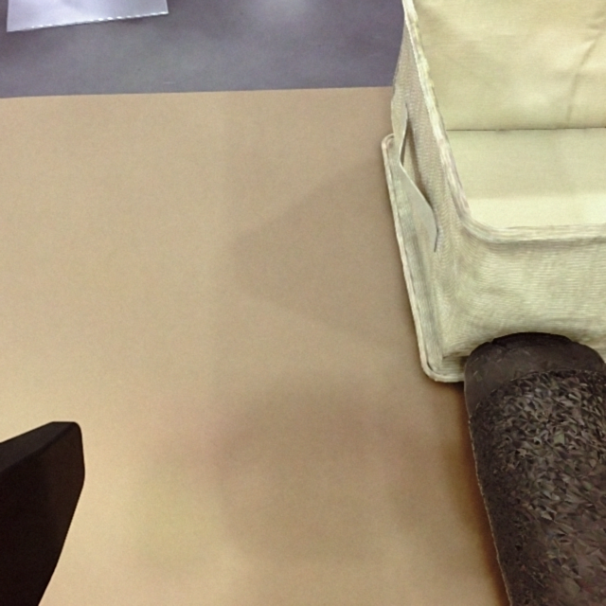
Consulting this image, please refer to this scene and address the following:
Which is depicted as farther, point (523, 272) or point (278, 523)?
point (278, 523)

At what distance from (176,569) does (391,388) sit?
0.165 m

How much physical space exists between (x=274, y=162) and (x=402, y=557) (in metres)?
0.310

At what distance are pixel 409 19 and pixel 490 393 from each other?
228 millimetres

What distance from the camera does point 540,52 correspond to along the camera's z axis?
50.7 centimetres

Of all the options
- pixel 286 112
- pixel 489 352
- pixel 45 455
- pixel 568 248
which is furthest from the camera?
pixel 286 112

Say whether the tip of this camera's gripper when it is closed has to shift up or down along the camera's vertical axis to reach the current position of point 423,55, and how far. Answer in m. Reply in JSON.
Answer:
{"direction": "up", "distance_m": 0.167}

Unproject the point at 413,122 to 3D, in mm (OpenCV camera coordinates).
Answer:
(72, -117, 456)

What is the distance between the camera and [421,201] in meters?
0.424

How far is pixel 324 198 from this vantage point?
1.734 feet

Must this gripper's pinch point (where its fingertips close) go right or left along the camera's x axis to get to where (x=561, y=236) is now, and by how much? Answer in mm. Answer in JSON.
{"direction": "right", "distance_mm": 113}

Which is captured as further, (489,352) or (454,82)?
(454,82)

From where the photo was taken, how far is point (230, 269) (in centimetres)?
49.0

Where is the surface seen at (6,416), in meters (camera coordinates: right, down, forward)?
(-0.180, 0.069, 0.425)

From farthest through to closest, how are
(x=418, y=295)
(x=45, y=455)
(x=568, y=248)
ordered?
(x=418, y=295)
(x=568, y=248)
(x=45, y=455)

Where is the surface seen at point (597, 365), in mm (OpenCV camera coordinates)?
(156, 33, 371)

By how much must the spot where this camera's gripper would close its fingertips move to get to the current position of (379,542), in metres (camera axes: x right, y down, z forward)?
(0.033, 0.108, 0.277)

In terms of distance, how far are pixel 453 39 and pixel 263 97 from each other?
0.172 meters

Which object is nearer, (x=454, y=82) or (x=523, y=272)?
(x=523, y=272)

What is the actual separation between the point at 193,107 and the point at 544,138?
28.4 centimetres

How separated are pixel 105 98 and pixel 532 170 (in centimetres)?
35.2

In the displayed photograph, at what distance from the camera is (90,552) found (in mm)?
381

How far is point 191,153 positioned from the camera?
1.819 ft

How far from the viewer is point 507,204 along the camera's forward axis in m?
0.501

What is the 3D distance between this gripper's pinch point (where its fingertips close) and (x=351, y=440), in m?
0.317

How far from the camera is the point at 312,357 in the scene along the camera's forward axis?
451 millimetres

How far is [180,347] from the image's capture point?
1.491ft
